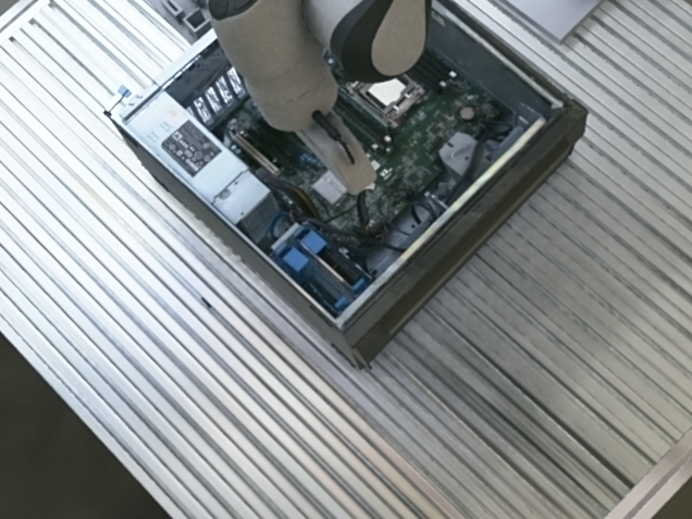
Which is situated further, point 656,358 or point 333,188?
point 333,188

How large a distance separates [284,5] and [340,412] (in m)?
0.573

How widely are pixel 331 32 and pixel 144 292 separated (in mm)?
592

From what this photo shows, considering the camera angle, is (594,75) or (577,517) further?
(594,75)

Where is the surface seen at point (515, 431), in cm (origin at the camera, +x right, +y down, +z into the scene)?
(21.8, 22.2, 140.4)

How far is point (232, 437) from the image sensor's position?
1.442m

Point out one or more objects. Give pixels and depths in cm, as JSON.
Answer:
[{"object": "empty blue drive caddy", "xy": [292, 260], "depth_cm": 133.7}]

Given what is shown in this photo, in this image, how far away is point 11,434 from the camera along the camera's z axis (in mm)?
2354

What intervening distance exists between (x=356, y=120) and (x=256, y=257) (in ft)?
0.938

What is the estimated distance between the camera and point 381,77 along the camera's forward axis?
3.537ft

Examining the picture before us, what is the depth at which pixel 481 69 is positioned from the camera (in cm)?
147.2

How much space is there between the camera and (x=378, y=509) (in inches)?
54.42

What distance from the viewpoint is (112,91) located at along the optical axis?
1654 millimetres

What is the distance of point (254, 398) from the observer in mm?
1469

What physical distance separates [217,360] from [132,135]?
0.320 metres

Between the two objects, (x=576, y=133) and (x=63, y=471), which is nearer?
(x=576, y=133)

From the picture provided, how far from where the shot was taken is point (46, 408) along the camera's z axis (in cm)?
236.4

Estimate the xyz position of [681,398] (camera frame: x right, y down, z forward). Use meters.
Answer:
(0.428, 0.178, 1.376)
